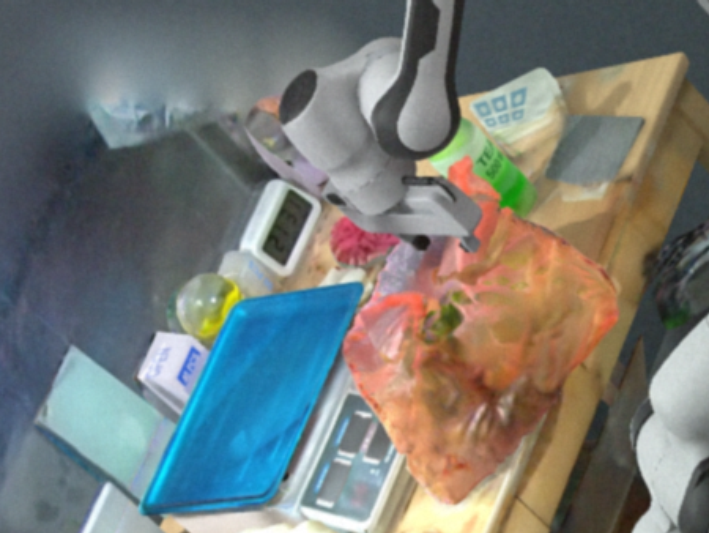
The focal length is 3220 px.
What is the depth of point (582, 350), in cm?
388.1
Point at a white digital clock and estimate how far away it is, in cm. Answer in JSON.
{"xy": [271, 232], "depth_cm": 440.6}
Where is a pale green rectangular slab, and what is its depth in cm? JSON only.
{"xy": [115, 434], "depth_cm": 423.0}
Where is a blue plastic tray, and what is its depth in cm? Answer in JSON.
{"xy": [270, 385], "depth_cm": 407.6}
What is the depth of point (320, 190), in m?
4.421
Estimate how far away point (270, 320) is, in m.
4.168
